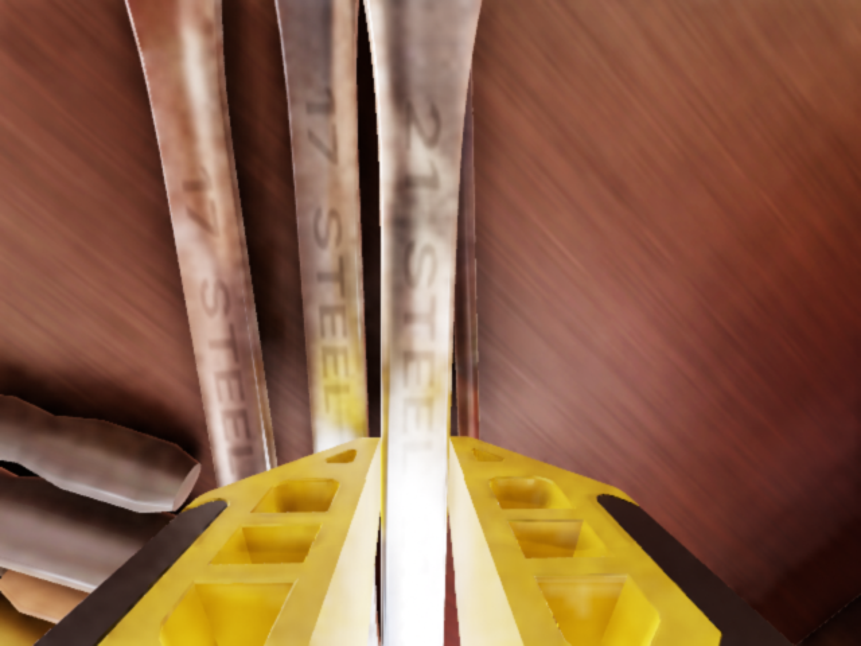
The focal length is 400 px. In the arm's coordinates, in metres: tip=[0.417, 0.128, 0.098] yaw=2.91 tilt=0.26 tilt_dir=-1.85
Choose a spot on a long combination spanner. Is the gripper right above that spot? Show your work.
Long combination spanner: at (202, 112)
Where the gripper would land: (414, 429)
Gap right in the picture: about -0.042 m
Gap up in the picture: about 0.073 m
Picture right, in the arm's axes = (cos(yaw), sin(yaw)) = (cos(2.91), sin(2.91)) = (-0.973, 0.230)
Picture up, in the arm's axes = (-sin(yaw), cos(yaw)) = (-0.230, -0.973)
Move = gap right * picture right + gap up * picture up = -0.042 * (-0.973, 0.230) + 0.073 * (-0.230, -0.973) = (0.024, -0.081) m
New position = tip + move = (0.417, 0.128) + (0.024, -0.081) = (0.441, 0.047) m
Length of the move = sqrt(0.024^2 + (-0.081)^2) = 0.084 m
Lined up (within 0.02 m)? 0.084 >= 0.02, so no
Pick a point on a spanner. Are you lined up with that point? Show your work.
Spanner: at (318, 93)
Where the gripper would land: (414, 429)
Gap right in the picture: about -0.020 m
Gap up in the picture: about 0.079 m
Picture right, in the arm's axes = (cos(yaw), sin(yaw)) = (cos(2.91), sin(2.91)) = (-0.973, 0.230)
Picture up, in the arm's axes = (-sin(yaw), cos(yaw)) = (-0.230, -0.973)
Move = gap right * picture right + gap up * picture up = -0.020 * (-0.973, 0.230) + 0.079 * (-0.230, -0.973) = (0.001, -0.081) m
New position = tip + move = (0.417, 0.128) + (0.001, -0.081) = (0.418, 0.047) m
Length of the move = sqrt(0.001^2 + (-0.081)^2) = 0.081 m
Lined up (within 0.02 m)? 0.081 >= 0.02, so no
